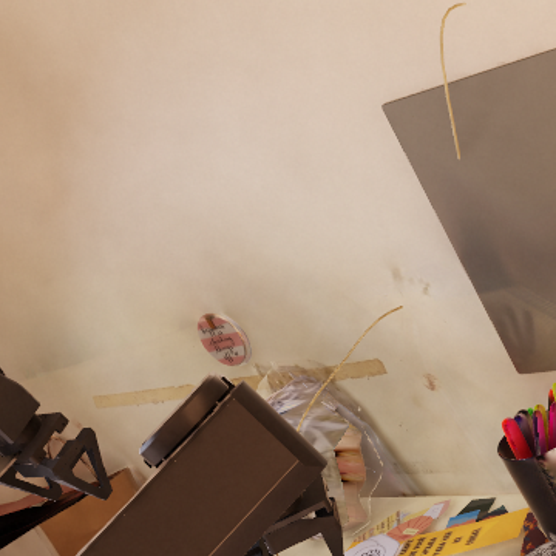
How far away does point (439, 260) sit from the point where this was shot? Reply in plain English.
Close to 1.40m.
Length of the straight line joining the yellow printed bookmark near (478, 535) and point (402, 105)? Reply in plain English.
Estimated: 0.44m.
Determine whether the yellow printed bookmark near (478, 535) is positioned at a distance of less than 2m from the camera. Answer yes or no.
yes
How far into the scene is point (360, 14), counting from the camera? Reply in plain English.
1.29m or so.
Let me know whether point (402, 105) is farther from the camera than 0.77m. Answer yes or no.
yes
